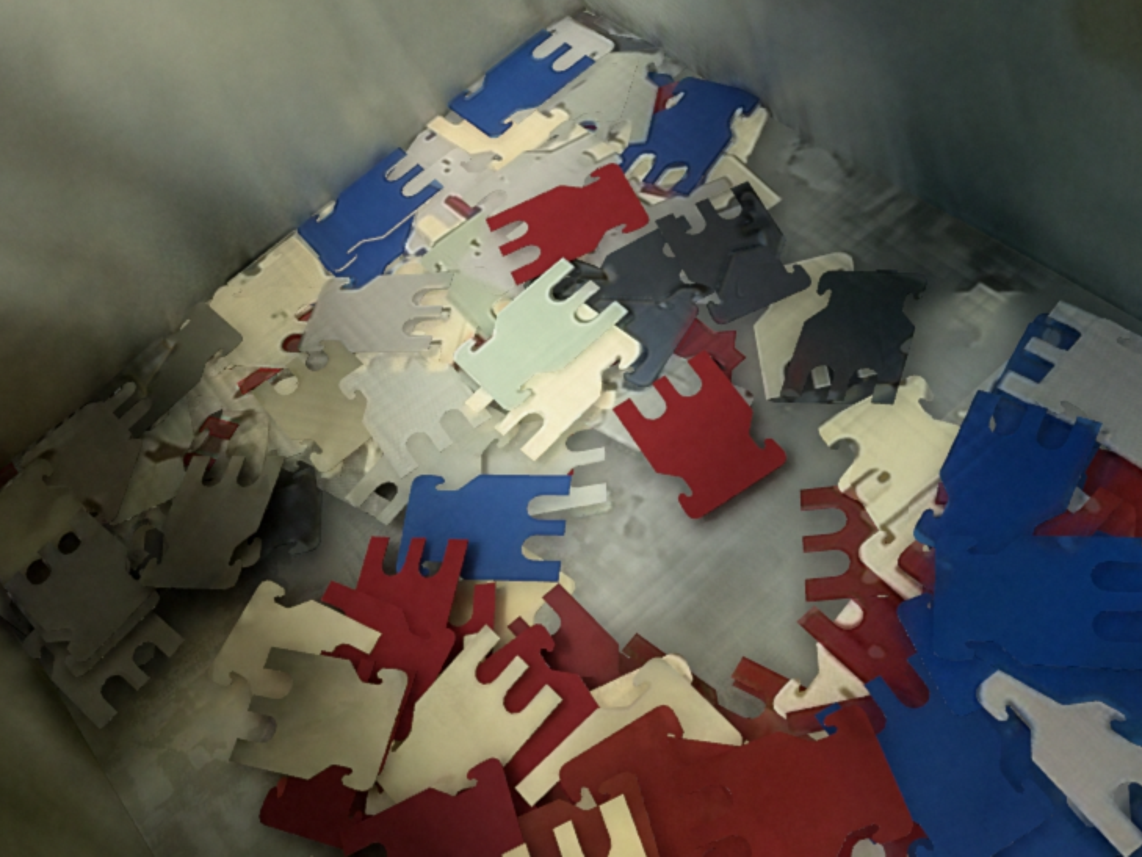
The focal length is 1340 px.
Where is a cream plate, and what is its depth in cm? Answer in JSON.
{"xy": [561, 403], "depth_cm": 66.5}
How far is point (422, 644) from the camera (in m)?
0.606
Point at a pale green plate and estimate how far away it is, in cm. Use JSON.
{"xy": [522, 337], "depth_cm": 69.0}
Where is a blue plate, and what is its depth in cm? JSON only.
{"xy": [1017, 480], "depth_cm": 56.6}
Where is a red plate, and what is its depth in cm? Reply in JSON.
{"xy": [780, 770], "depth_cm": 52.1}
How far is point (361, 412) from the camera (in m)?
0.698
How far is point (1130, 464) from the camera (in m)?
0.569
